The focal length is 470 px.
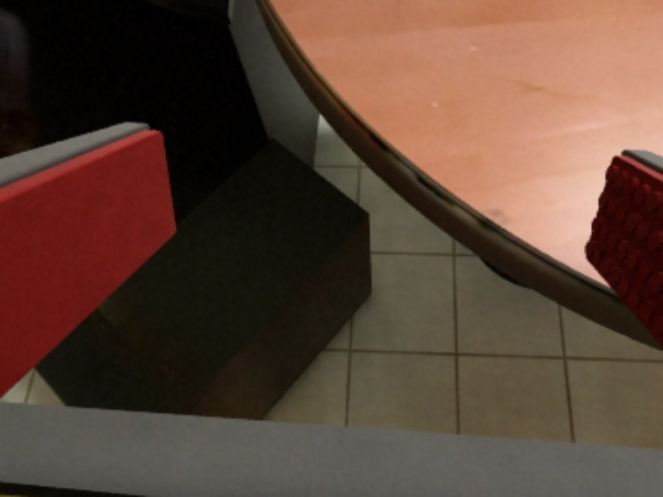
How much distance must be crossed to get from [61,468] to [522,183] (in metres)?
0.170

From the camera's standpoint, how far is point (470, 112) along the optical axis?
0.181m

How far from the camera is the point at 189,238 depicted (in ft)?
1.979

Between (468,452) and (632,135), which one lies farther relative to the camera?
(632,135)

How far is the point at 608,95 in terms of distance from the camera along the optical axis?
17.8 cm

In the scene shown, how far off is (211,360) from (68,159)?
50.0 cm

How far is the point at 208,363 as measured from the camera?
21.28 inches

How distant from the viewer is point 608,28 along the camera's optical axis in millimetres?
190

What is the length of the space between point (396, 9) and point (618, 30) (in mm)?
92

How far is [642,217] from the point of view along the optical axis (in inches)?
2.91

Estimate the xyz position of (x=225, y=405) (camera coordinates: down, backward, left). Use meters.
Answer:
(0.211, -0.632, 0.139)

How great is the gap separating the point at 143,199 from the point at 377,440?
0.076 meters

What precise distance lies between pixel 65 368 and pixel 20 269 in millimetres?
577

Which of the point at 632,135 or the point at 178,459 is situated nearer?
the point at 178,459

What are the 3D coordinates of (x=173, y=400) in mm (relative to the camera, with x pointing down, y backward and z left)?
(169, -529, 173)

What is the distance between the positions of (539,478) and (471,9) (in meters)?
0.217

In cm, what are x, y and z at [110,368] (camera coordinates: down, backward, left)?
(13.8, -54.9, 24.9)

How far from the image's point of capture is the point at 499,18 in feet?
0.646

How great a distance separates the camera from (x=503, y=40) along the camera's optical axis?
7.57 inches

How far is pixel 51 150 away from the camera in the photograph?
0.073m

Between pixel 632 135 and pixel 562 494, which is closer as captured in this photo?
pixel 562 494
